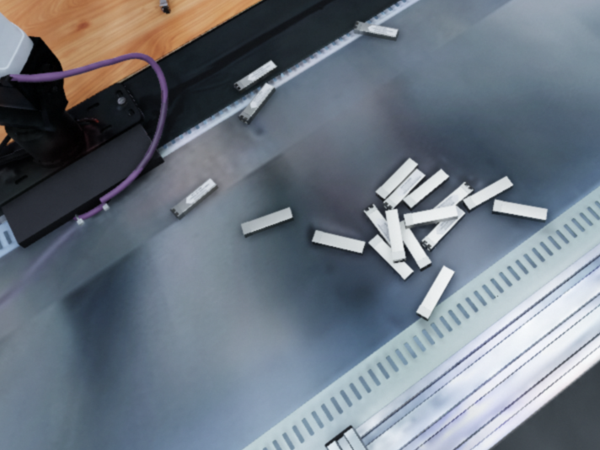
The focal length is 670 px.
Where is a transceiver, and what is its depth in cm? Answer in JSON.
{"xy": [441, 286], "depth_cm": 69.2}
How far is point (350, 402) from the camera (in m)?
0.658
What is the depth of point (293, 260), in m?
0.728
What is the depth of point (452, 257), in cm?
71.4
